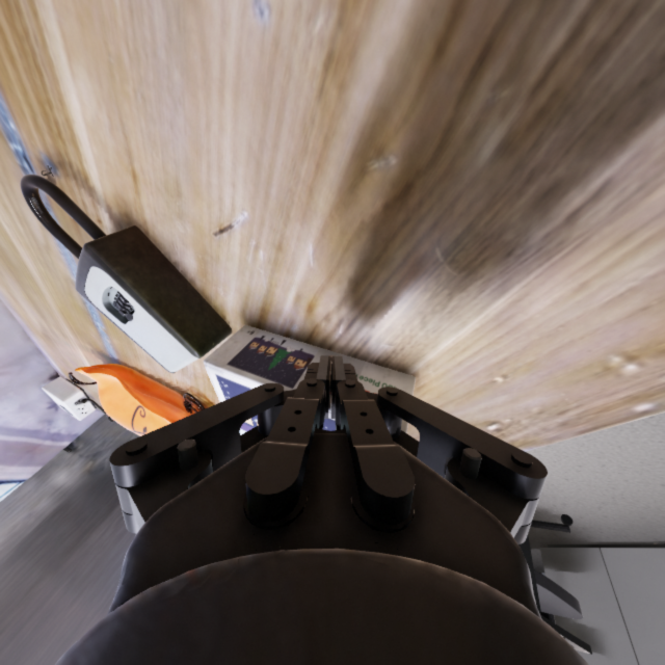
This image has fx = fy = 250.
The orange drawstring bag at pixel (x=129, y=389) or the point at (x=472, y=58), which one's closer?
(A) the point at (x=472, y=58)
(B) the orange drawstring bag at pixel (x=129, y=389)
A
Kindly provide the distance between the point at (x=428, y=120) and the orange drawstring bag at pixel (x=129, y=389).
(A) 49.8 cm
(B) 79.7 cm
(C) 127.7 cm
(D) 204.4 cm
A
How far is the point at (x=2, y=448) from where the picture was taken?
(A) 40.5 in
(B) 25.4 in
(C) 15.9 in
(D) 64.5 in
B
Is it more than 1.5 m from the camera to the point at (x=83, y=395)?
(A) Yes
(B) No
B
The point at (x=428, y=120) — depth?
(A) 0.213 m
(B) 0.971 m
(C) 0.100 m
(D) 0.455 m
C
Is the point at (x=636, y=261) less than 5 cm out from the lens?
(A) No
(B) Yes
A
